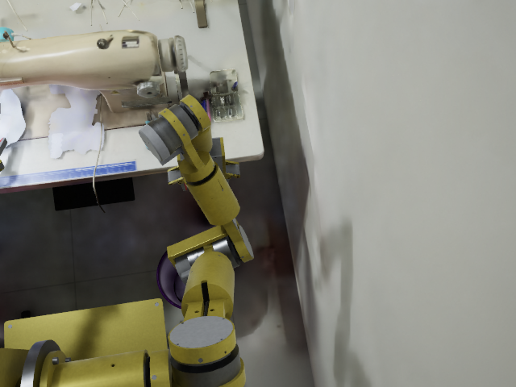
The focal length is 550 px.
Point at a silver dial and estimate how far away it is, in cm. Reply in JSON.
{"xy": [143, 88], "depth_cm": 125.8}
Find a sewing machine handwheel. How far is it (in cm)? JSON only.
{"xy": [168, 52], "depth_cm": 123.2}
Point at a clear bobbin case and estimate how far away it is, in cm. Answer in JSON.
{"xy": [225, 86], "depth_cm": 143.6}
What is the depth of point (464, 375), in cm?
70.4
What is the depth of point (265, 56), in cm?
208.9
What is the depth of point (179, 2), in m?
1.508
